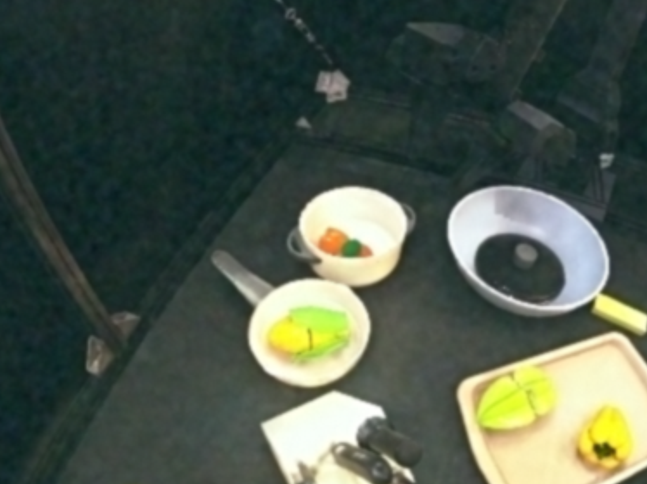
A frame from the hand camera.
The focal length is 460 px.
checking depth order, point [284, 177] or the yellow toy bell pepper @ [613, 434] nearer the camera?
The yellow toy bell pepper @ [613, 434].

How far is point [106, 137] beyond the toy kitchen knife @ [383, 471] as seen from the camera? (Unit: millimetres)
184 millimetres.

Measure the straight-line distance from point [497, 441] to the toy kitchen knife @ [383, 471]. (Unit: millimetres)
220 millimetres.

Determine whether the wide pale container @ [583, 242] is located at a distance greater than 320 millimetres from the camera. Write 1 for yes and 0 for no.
1

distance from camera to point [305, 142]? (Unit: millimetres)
706 millimetres.

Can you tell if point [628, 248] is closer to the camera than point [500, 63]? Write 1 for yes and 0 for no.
0

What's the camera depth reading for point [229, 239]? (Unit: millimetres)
566 millimetres.

